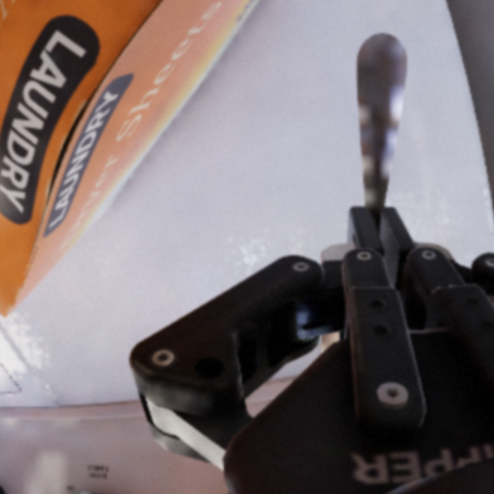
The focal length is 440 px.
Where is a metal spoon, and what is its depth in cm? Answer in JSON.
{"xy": [385, 66], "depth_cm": 14.7}
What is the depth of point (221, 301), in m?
0.101
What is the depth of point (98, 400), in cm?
35.8
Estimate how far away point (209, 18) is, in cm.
16.4
